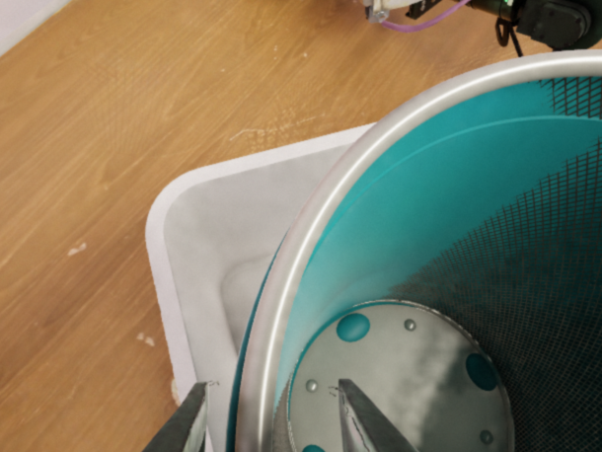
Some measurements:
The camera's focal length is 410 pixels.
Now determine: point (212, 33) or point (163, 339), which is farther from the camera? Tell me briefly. It would be point (212, 33).
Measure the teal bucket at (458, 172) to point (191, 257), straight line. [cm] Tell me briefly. It's about 19.4 centimetres.
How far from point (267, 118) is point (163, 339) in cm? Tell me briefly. It's about 27.4 centimetres.
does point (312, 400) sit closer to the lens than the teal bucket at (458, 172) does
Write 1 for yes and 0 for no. 0
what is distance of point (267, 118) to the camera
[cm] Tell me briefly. About 48.5 centimetres from the camera.
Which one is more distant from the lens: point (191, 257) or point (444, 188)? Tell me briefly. The more distant is point (191, 257).
